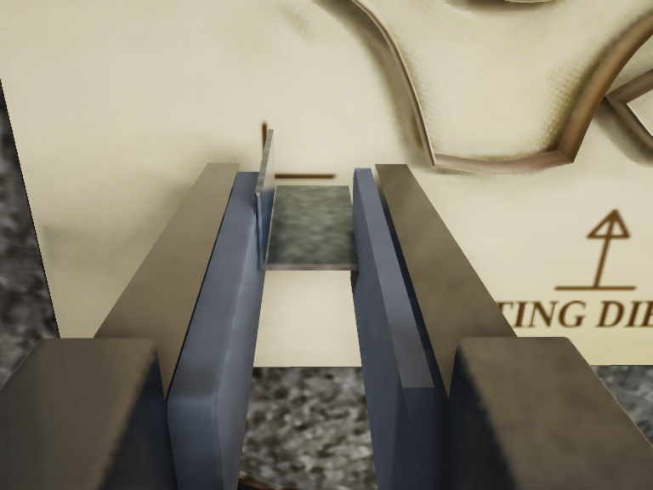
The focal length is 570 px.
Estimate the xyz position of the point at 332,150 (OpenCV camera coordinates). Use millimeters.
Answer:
(1, -16, 93)

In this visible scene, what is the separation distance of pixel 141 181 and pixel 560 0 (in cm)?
7.1

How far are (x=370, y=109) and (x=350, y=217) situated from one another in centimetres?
2.3

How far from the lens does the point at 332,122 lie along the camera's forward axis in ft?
0.299

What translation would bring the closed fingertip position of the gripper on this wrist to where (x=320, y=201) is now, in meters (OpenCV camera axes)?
(0.002, -0.003, 0.005)

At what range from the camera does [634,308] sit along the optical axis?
108 mm

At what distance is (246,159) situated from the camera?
0.307ft

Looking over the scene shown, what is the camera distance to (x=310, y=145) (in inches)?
3.65

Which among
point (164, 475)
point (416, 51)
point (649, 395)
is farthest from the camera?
point (649, 395)

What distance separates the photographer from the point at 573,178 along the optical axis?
96 millimetres

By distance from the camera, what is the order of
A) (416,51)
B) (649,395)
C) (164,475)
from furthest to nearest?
1. (649,395)
2. (416,51)
3. (164,475)

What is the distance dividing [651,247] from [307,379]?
3.15 inches

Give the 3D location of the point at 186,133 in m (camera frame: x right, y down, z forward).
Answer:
(-0.022, -0.018, 0.091)

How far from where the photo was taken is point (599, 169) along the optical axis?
0.096m

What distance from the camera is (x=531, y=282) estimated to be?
0.105m

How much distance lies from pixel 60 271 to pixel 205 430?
0.077 m

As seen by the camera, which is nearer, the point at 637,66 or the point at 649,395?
the point at 637,66

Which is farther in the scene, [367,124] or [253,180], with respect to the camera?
[367,124]

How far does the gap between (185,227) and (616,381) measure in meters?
0.127

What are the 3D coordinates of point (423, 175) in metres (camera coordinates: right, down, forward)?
(0.016, -0.012, 0.096)

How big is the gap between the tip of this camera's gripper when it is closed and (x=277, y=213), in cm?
0.4

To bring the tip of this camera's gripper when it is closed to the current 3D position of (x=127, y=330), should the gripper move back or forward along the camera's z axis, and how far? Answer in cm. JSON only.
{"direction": "back", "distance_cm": 3.5}

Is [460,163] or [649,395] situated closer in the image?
[460,163]

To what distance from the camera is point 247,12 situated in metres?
0.084

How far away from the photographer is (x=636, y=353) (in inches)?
4.45

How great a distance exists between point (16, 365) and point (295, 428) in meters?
0.069

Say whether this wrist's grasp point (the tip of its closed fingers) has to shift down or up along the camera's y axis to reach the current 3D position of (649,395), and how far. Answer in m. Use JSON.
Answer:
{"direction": "down", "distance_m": 0.041}
